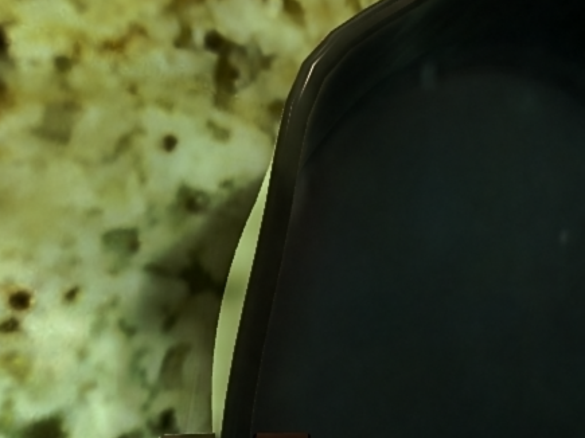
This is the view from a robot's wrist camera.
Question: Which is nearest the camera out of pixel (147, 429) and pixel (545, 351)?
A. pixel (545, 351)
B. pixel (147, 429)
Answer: B

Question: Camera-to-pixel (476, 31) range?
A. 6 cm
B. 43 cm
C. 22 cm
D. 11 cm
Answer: D

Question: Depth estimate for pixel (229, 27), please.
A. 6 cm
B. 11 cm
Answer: B

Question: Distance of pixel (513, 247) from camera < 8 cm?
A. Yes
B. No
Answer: B

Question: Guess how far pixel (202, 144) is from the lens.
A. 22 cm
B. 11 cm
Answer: B

